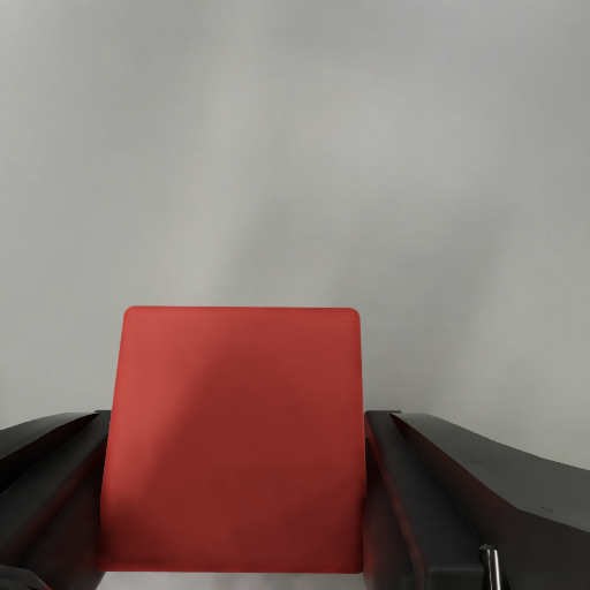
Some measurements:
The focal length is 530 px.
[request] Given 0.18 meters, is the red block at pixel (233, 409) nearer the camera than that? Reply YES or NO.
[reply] YES
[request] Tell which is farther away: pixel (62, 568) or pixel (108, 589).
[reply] Looks like pixel (108, 589).
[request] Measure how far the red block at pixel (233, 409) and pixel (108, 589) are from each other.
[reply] They're about 0.106 meters apart.
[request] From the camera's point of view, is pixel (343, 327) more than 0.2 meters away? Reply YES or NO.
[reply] NO
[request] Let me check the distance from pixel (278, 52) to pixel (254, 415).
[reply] Looks like 0.175 meters.
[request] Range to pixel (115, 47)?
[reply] Maybe 0.211 meters.
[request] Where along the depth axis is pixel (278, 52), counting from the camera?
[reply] Around 0.210 meters.
